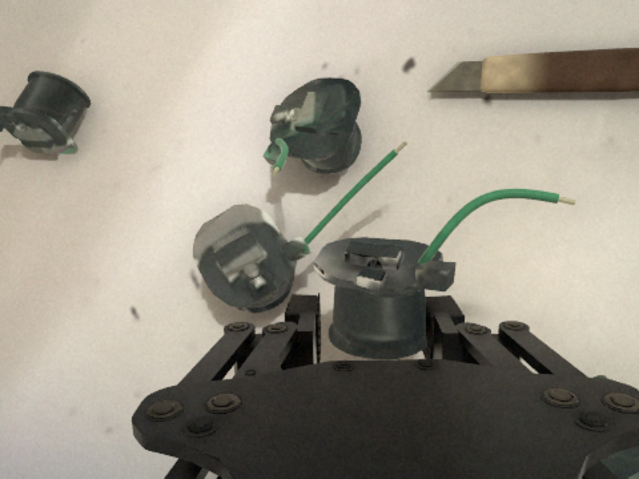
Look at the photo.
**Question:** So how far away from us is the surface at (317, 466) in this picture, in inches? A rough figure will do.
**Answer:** 3

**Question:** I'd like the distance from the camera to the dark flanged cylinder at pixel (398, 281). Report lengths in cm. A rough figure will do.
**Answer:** 14

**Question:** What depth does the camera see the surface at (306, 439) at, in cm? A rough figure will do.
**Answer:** 9

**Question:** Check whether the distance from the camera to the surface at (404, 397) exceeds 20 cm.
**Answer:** No.

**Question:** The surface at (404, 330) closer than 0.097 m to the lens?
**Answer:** No.

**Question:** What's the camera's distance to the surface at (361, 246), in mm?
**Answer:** 156

